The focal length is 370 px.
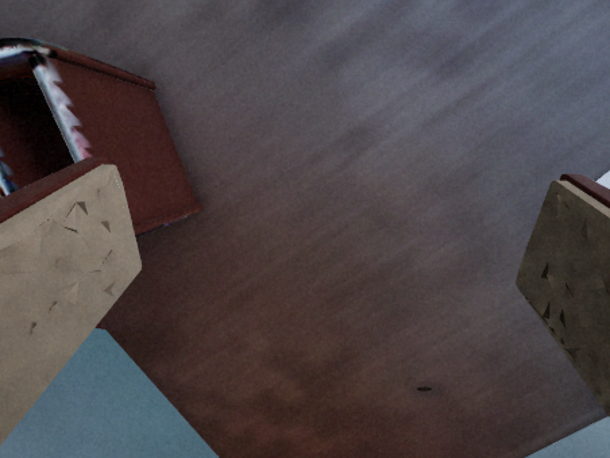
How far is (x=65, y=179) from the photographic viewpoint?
0.058 metres

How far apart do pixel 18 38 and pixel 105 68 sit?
54mm

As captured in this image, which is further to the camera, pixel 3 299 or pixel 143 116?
pixel 143 116

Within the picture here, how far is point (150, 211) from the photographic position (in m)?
0.228

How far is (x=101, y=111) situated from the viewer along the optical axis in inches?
8.39

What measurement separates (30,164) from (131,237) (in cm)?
19.0

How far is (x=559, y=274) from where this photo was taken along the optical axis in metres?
0.059

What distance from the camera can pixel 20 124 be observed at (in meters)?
0.218

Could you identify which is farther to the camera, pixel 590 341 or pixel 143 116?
pixel 143 116

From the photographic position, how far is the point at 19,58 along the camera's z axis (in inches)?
7.05

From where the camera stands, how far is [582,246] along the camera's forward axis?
5.4 cm

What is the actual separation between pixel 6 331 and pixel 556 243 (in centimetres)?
7.9

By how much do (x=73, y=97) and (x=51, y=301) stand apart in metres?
0.179

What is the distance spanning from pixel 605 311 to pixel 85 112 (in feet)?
0.743

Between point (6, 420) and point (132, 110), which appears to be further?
point (132, 110)

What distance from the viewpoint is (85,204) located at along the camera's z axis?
5.8 centimetres

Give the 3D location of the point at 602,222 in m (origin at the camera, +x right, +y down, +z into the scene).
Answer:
(0.042, -0.001, 0.050)

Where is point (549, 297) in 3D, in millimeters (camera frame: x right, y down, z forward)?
(42, 12, 61)

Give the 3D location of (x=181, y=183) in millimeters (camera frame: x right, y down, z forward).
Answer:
(-92, -33, 283)

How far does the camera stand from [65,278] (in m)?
0.055
